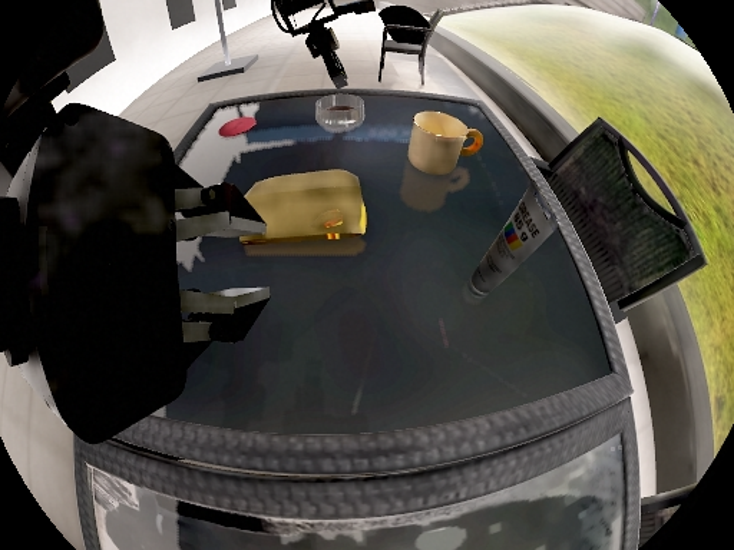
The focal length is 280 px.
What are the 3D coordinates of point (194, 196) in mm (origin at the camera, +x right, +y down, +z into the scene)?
(-72, -33, 97)

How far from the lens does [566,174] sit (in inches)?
24.04

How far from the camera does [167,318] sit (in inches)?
2.52

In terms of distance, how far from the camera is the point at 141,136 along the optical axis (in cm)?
5.0

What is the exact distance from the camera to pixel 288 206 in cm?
34.6

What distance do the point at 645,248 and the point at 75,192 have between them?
0.77 meters

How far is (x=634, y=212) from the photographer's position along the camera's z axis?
42.1 cm

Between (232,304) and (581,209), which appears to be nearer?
(232,304)

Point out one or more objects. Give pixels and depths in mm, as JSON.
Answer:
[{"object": "round red coaster", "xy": [237, 126], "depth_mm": 525}, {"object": "crinkled gold sheet", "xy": [320, 218], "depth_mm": 337}, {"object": "cream mug", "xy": [436, 153], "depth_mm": 406}, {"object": "small round dish", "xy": [329, 115], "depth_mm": 496}]

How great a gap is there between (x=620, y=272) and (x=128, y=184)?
2.477 feet

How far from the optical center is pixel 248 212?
0.14 m

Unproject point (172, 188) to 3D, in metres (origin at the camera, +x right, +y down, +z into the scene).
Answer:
(-0.058, -0.026, 0.066)

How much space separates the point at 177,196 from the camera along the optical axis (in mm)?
87

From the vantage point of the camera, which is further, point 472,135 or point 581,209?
point 581,209

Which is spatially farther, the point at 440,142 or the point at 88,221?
the point at 440,142

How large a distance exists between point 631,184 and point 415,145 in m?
0.56

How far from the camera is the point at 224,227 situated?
11.4cm

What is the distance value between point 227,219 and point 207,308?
4.3 cm
